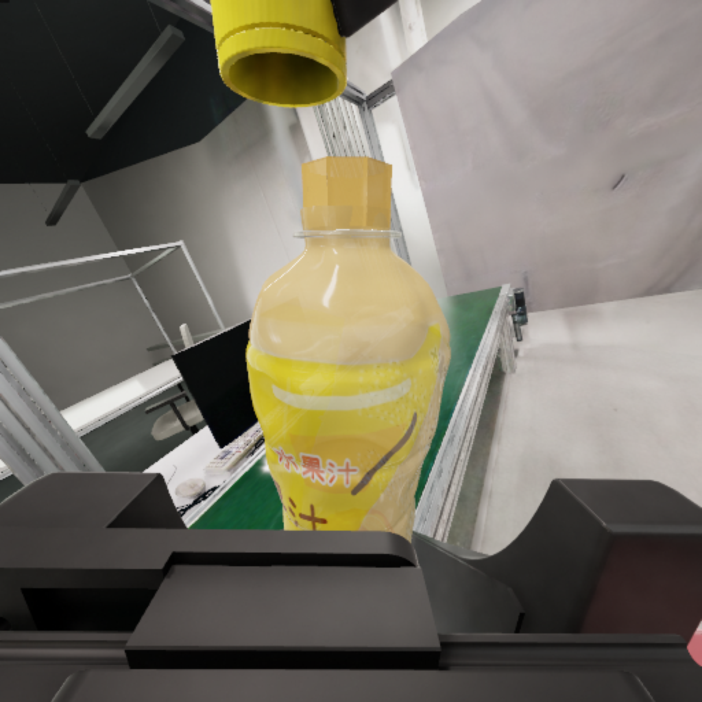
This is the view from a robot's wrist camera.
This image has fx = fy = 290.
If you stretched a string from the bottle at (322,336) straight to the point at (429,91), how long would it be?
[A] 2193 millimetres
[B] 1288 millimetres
B

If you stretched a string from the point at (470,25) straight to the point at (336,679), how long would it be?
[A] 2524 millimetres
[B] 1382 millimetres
B

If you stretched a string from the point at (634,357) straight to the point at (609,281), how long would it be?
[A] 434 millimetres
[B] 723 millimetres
A

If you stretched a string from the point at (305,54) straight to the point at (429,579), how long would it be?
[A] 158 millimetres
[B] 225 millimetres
A

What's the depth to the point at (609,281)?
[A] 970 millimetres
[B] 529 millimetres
A

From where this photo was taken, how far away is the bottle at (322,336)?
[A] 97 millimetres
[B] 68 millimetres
B

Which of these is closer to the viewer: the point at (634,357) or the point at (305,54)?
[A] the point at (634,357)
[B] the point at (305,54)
B

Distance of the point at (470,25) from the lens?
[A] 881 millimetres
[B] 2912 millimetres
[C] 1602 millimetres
A

